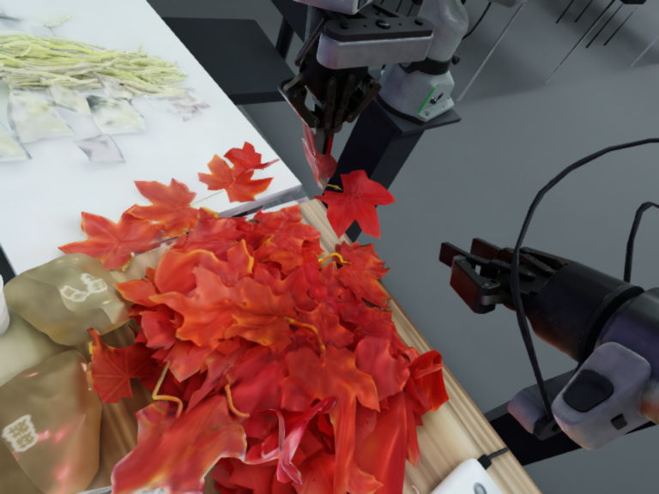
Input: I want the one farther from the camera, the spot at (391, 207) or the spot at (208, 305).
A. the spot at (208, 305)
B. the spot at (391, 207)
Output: B
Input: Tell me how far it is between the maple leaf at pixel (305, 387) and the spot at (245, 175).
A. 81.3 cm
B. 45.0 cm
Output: B
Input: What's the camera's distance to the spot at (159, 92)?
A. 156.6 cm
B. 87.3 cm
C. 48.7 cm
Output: B
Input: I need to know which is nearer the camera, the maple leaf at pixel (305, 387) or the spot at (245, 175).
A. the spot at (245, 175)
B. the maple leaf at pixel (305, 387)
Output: B
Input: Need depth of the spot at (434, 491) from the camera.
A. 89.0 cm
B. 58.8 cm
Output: B
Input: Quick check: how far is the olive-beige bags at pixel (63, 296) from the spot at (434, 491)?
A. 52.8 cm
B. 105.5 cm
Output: A
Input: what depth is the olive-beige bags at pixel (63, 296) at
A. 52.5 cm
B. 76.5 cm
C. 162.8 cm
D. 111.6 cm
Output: A
